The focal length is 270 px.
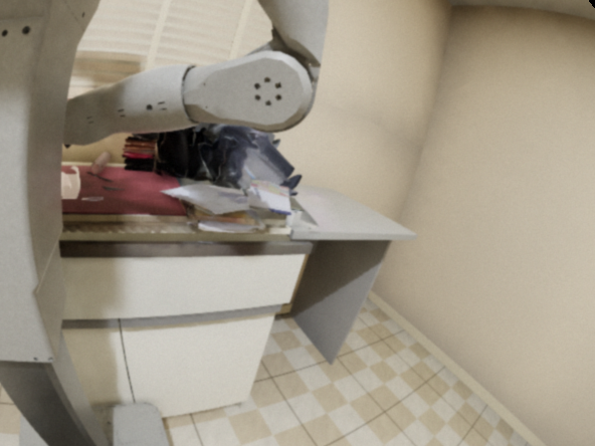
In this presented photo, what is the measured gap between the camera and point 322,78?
48.16 inches

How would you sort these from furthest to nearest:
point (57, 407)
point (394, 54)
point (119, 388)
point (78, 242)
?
point (394, 54) > point (119, 388) > point (78, 242) > point (57, 407)

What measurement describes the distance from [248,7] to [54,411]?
140.6 centimetres

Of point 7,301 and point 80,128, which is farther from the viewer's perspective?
point 80,128

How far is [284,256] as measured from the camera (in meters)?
0.691

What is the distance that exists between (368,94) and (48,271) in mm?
1586

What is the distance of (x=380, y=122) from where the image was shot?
1.539 metres

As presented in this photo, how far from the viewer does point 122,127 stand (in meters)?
0.342

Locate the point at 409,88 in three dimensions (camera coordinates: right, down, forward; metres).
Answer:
(0.752, -0.887, 1.563)

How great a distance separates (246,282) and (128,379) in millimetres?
484

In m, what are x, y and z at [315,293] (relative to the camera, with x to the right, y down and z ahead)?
(0.106, 0.411, 1.553)

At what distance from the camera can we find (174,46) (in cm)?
82.4

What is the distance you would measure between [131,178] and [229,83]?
582mm

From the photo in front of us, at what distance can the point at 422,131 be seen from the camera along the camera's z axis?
1.794m

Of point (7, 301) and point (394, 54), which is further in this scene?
point (394, 54)

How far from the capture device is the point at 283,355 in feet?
4.551

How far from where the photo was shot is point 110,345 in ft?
1.745
